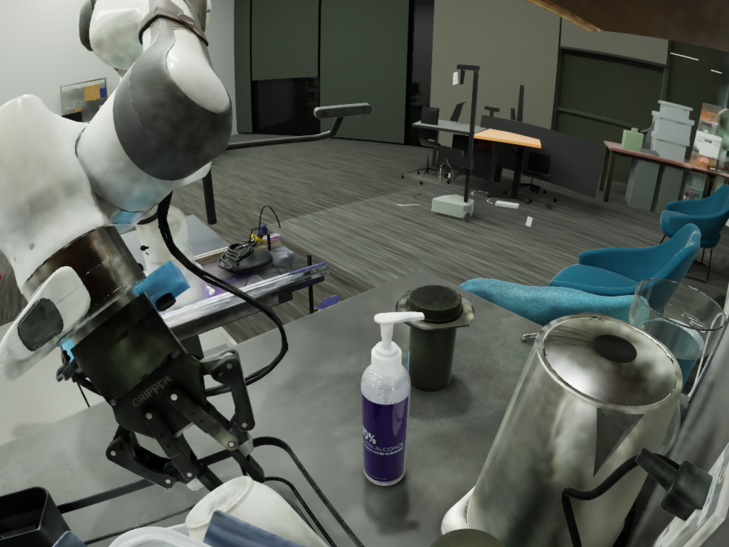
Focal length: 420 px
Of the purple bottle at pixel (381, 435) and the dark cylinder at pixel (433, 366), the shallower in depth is the purple bottle.
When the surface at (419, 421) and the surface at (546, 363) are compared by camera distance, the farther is the surface at (419, 421).
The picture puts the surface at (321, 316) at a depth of 75 cm.
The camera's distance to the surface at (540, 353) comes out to 26 cm.
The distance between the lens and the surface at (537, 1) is 37 cm.
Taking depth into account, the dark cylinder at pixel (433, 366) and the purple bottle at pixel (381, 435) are 18 cm apart.
